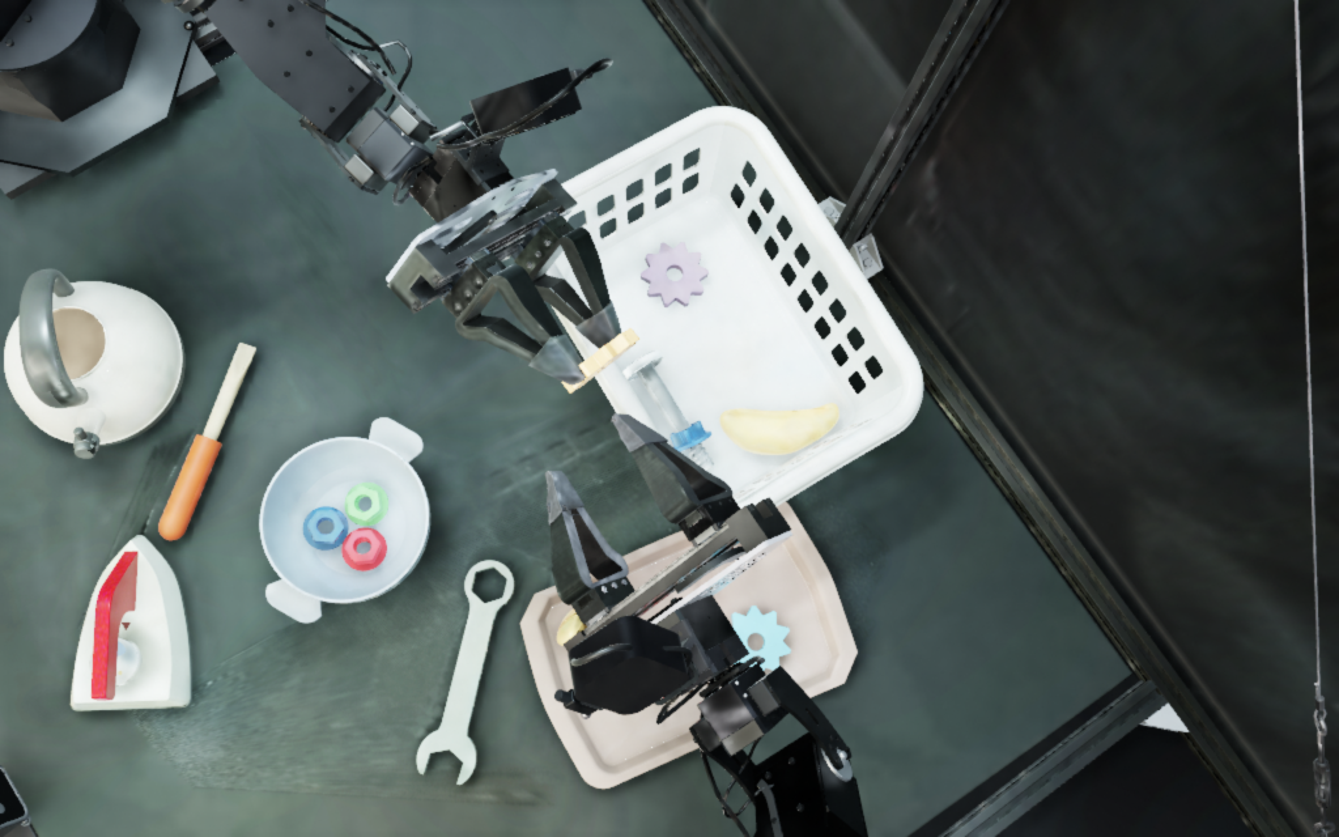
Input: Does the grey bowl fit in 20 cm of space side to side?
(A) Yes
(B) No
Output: A
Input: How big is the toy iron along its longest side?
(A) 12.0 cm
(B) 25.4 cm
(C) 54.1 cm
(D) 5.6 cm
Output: A
